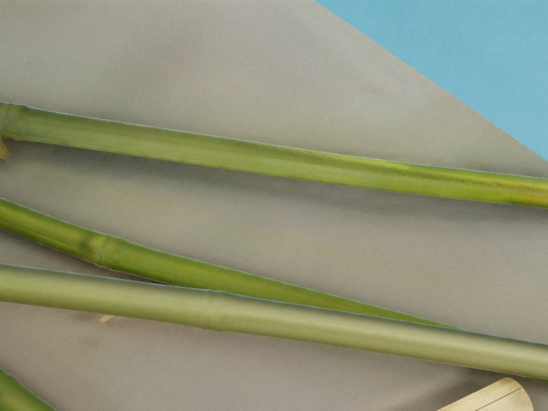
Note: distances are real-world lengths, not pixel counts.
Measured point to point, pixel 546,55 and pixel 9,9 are 0.72 metres apart.
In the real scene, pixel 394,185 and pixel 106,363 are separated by 0.14 metres, point to point.
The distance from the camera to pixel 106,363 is 0.58 metres.
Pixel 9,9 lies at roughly 0.70 metres from the camera.
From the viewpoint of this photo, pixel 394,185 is 0.63 metres away.
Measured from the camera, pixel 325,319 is 0.56 metres away.
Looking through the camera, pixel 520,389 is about 0.56 metres away.
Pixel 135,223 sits 0.63 metres from the camera.
